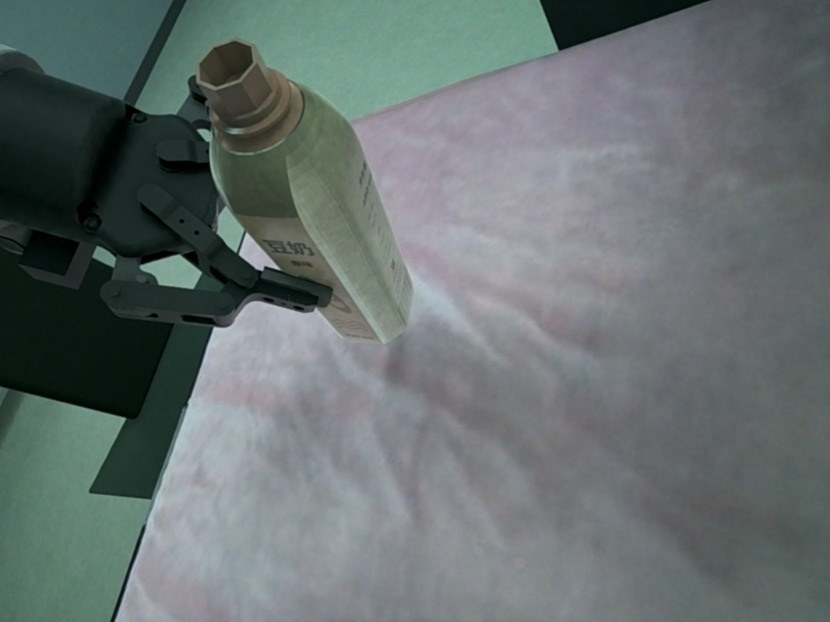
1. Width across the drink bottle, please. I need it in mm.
62
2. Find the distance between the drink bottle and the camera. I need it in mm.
180
